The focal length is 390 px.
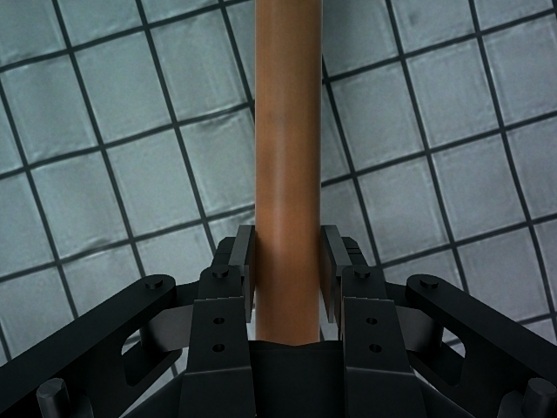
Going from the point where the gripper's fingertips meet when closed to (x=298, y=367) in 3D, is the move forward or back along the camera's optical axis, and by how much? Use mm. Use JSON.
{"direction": "back", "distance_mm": 74}

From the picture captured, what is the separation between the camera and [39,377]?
77mm

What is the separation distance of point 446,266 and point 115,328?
15.8 centimetres

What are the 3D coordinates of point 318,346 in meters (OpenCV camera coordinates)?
(0.009, 0.031, 0.089)

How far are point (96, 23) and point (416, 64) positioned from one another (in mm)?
154

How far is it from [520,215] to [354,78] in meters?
0.105

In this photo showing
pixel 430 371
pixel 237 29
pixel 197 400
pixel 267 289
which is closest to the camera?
pixel 197 400

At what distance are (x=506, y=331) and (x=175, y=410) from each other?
0.247 ft

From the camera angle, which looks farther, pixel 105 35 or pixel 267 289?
pixel 105 35

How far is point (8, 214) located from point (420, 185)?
20.2 cm

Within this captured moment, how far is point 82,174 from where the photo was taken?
0.619ft

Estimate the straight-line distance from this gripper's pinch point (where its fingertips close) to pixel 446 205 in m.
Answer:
0.089

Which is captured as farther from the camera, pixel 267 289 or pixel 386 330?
pixel 267 289

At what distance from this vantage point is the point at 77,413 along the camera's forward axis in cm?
7.8

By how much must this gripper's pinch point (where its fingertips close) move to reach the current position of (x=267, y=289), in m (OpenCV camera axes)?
(-0.008, 0.012, -0.011)

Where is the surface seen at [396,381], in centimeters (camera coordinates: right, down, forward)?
(2.0, 3.0, 6.6)

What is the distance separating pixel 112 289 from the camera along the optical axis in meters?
0.191

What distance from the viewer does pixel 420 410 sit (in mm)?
61

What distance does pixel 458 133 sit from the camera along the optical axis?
0.189 metres

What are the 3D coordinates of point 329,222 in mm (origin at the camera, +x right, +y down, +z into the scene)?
(25, 7, 190)

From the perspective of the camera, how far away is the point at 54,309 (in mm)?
191

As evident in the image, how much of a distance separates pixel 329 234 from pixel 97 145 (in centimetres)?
12.2

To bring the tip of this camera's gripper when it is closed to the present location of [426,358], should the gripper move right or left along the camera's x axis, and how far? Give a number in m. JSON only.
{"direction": "right", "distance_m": 0.038}

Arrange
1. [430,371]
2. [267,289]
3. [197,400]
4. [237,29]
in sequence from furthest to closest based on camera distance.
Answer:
1. [237,29]
2. [267,289]
3. [430,371]
4. [197,400]

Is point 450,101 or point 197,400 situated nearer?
point 197,400

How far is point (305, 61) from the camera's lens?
5.46 inches

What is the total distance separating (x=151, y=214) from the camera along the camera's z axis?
0.190m
